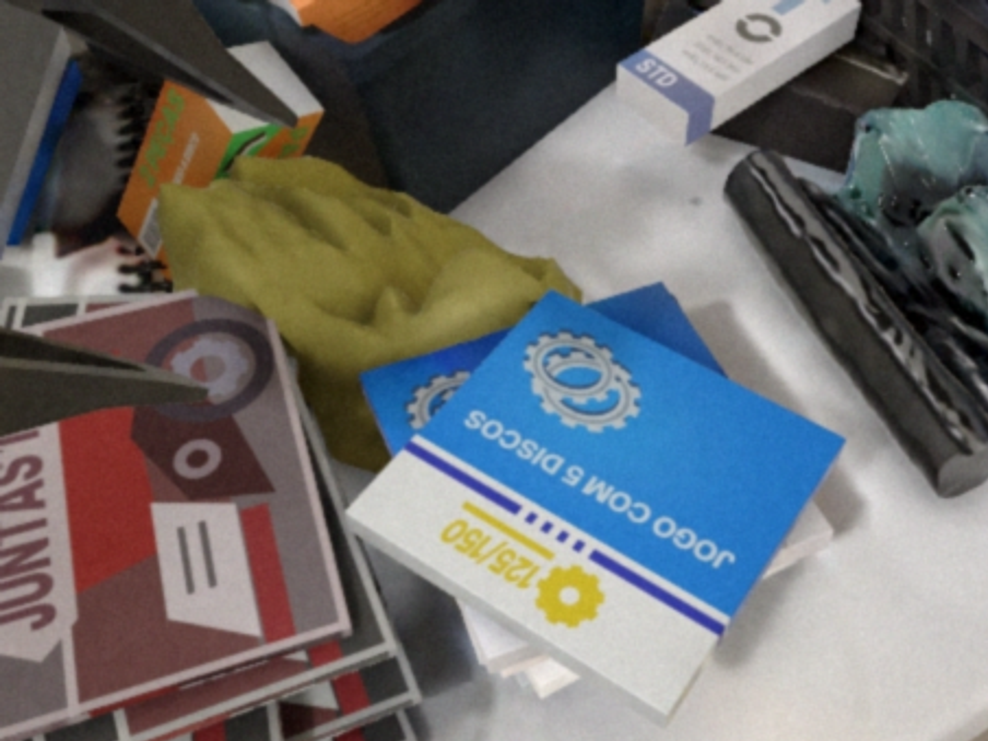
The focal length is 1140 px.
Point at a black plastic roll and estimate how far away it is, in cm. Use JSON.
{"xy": [862, 296], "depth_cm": 51.2}
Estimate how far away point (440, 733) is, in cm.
43.3
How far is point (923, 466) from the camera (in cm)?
48.3
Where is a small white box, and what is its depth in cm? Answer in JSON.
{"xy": [728, 53], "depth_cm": 56.2}
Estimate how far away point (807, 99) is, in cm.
58.7
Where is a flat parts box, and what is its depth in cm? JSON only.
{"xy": [665, 492], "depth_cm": 39.1}
